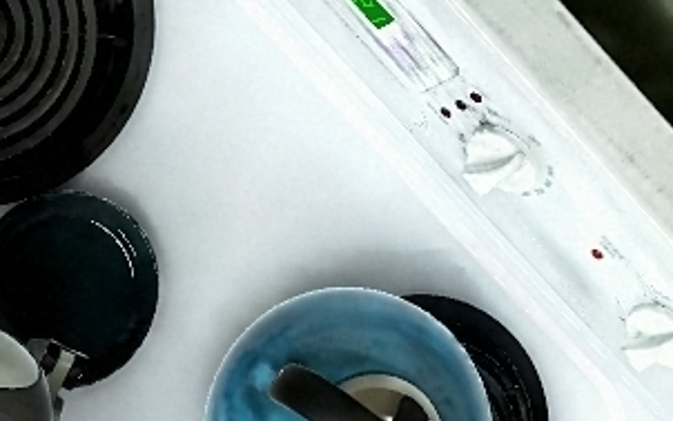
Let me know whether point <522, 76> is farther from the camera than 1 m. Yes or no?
Yes
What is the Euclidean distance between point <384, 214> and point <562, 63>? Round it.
0.3 m
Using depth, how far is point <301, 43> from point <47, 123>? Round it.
0.2 m
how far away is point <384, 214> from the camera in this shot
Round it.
2.0 m
